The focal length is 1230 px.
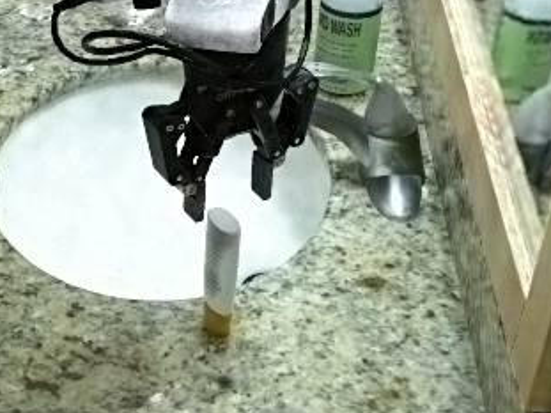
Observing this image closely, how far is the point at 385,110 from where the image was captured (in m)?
1.203

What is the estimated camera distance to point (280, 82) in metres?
0.837

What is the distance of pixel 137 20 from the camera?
4.917ft

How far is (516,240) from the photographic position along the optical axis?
952 mm

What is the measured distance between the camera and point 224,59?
86.7cm

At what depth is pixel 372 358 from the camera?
1.035 meters

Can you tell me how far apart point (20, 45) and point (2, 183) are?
219 millimetres

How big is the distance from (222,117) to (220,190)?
20.88 inches

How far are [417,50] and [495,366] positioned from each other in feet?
1.763

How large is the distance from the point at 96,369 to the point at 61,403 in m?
0.048

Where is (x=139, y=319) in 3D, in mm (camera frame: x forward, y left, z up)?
(1053, 118, -98)

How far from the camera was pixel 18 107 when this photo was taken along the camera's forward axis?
4.334 feet

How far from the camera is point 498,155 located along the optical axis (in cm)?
104.8

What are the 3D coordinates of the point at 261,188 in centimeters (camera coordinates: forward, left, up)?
(98.7, 1.2, 1.4)

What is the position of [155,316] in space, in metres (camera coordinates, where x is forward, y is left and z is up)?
(1.058, 0.105, -0.095)

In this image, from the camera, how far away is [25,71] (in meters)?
1.383
